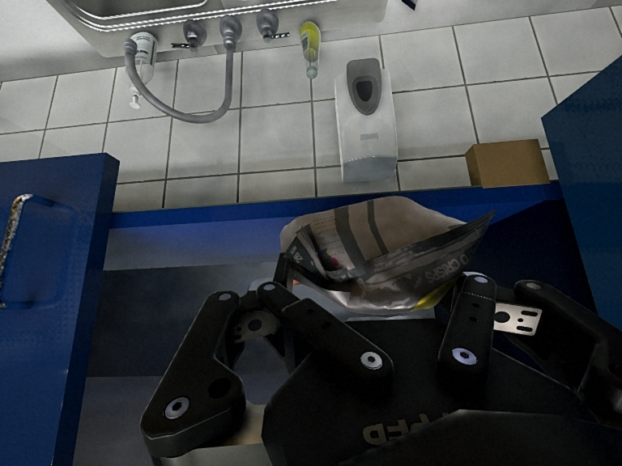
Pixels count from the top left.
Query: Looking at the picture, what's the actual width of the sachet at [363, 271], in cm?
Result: 6.4 centimetres
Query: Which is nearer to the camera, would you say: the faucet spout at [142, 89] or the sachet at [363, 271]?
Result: The sachet
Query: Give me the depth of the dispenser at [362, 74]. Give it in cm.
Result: 57.6 centimetres
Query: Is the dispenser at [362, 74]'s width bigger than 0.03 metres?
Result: Yes
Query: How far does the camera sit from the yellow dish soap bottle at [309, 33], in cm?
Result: 67.4 centimetres
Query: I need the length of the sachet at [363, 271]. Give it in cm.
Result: 9.9 centimetres
